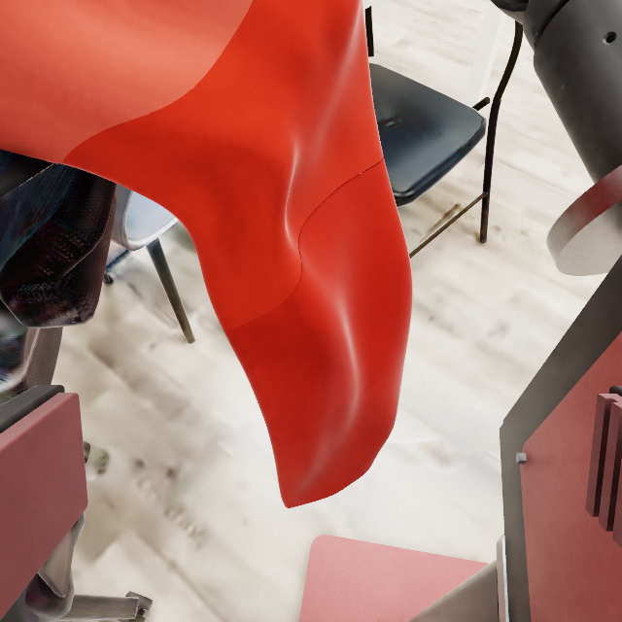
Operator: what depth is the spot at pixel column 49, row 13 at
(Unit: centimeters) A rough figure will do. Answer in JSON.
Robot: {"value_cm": 8}
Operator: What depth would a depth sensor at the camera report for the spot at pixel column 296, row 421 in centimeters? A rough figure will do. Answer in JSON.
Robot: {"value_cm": 20}
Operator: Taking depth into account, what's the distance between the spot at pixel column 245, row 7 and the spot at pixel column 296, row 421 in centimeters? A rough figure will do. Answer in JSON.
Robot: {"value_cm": 15}
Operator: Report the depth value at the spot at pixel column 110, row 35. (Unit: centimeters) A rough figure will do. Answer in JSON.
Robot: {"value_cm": 8}
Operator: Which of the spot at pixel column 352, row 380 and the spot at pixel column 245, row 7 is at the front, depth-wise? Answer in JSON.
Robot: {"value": "spot at pixel column 245, row 7"}
